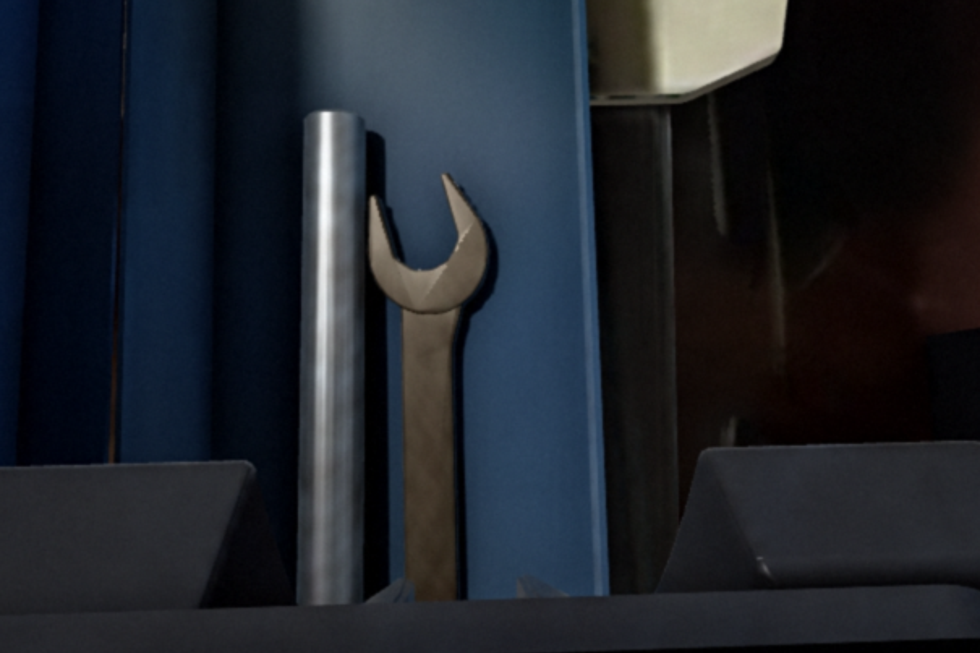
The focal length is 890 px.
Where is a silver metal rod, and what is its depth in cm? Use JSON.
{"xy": [326, 360], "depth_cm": 18.5}
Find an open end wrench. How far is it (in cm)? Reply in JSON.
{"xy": [423, 413], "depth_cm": 19.2}
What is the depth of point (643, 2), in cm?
20.8
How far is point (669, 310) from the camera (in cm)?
20.6
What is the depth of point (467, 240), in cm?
19.5
